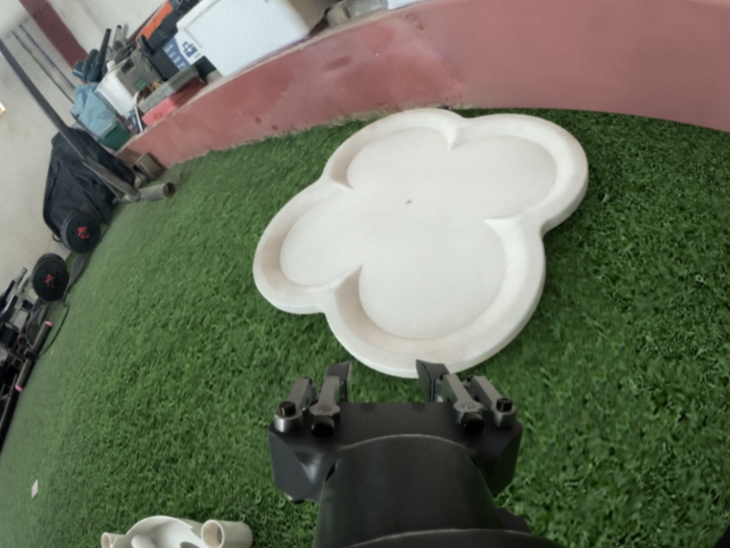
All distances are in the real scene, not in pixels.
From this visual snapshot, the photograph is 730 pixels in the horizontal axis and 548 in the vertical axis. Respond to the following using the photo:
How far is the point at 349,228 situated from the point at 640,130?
1.533 feet

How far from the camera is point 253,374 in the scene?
1.414 ft

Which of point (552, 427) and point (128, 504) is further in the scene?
point (128, 504)

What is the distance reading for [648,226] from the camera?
0.314m

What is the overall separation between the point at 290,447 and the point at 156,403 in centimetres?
51.9

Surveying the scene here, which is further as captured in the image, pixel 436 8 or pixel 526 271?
pixel 436 8

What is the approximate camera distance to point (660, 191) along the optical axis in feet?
1.078

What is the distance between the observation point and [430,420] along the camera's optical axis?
122 millimetres

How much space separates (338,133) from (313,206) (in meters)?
0.274

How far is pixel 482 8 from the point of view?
40.6cm

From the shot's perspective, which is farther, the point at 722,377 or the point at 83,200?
the point at 83,200

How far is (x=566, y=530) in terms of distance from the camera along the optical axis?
0.657ft

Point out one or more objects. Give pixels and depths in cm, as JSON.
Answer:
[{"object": "long dark pole", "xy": [88, 161], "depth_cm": 112.5}, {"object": "exercise machine", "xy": [25, 342], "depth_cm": 103.6}, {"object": "dumbbell", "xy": [46, 282], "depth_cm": 111.6}, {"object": "white clover-shaped tray", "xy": [385, 278], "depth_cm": 40.2}]

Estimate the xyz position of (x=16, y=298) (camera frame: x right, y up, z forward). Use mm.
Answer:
(-1450, -74, 968)

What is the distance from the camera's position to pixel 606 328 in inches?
11.08

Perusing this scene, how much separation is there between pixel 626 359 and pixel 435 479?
0.965 ft

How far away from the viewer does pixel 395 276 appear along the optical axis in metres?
0.396

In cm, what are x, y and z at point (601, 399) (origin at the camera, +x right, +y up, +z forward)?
(20.7, -10.8, 24.9)
